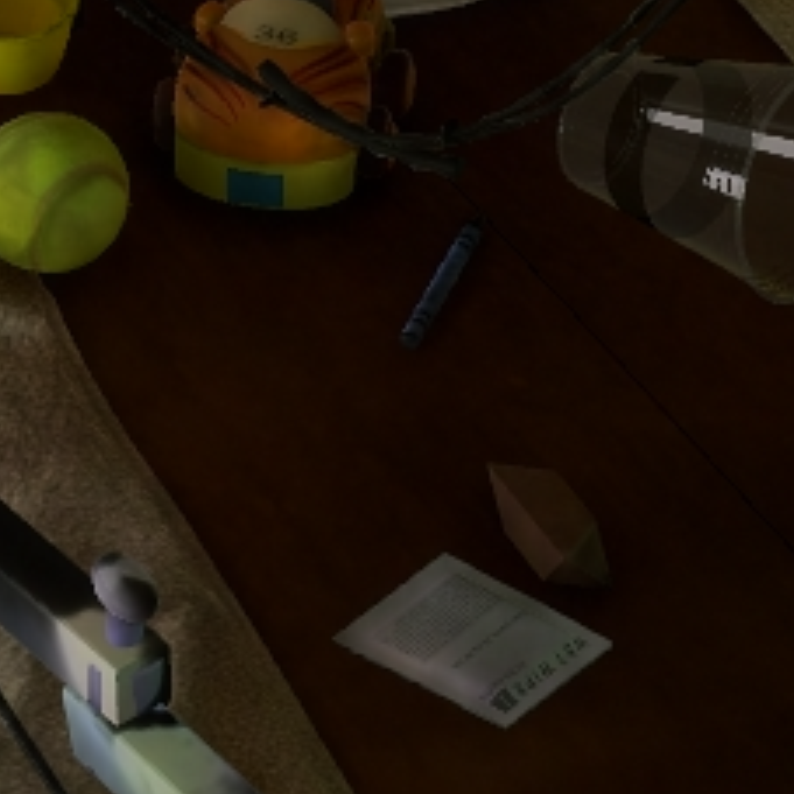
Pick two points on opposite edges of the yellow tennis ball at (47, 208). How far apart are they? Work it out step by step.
Physical span: about 6.3 cm
Opposite edges: (47, 111), (47, 271)
Span in pixels = 271 - 111 = 160 px
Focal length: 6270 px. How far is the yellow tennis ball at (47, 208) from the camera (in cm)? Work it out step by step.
Distance = focal length * physical span / span in pixels = 6270 * 6.3 / 160 = 246.9 cm
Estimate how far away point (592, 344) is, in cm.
247.0
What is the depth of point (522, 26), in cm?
264.9
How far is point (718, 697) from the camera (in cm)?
229.8
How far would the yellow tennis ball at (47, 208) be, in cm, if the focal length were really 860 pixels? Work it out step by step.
Distance = focal length * physical span / span in pixels = 860 * 6.3 / 160 = 33.9 cm
